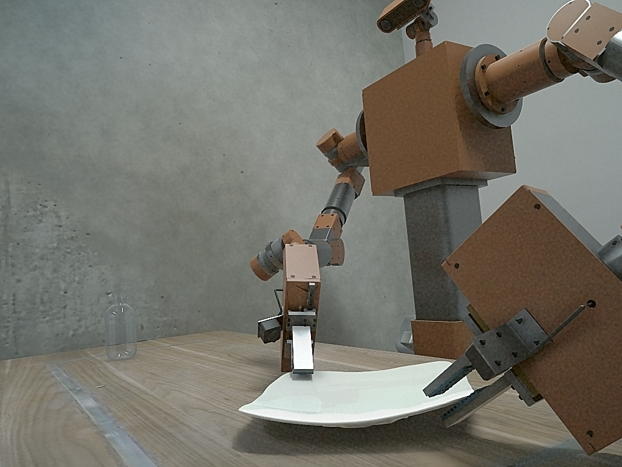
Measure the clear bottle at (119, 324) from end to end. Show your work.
Actual size ≈ 13.8 cm
Endpoints: (118, 293), (121, 359)
Apparent size = √((121 - 118)² + (359 - 293)²) = 66 px
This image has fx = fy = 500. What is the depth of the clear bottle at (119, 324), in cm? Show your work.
Depth = focal length × actual size / apparent size = 500 × 13.8 / 66 = 104.5 cm
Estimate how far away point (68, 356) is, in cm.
120.1
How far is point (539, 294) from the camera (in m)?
0.338
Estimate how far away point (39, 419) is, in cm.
58.3
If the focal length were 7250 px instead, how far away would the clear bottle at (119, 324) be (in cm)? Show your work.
Depth = focal length × actual size / apparent size = 7250 × 13.8 / 66 = 1515.9 cm
